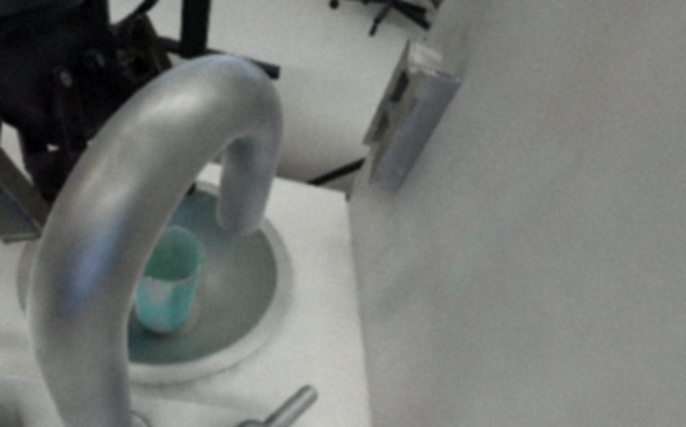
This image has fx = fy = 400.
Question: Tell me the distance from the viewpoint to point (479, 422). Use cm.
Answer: 14.0 cm

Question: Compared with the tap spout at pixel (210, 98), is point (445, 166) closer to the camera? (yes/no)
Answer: no

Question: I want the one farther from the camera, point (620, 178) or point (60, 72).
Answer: point (60, 72)

